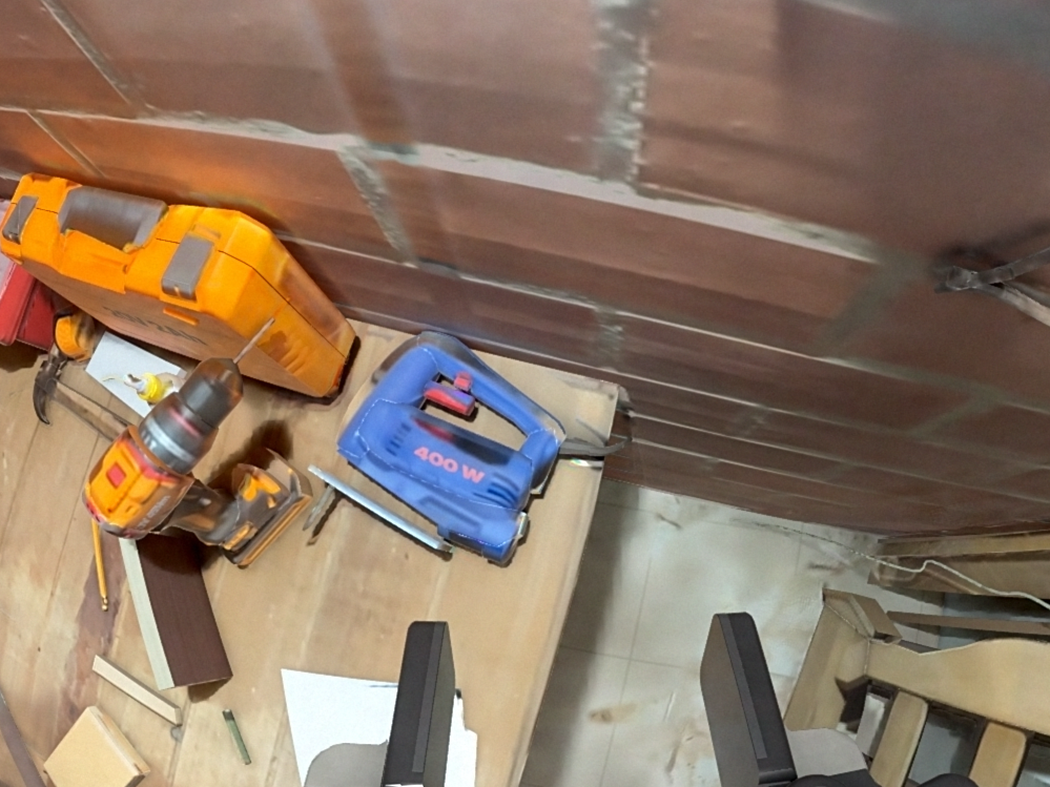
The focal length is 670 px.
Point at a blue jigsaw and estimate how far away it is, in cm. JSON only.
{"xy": [434, 472], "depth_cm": 57.8}
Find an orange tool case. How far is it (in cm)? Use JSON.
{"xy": [74, 232], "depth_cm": 49.1}
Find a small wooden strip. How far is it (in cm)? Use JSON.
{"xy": [127, 685], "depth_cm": 54.8}
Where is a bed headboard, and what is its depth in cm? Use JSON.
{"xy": [863, 632], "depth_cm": 99.3}
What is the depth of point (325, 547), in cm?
61.5
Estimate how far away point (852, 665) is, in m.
0.992
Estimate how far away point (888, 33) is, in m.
0.186
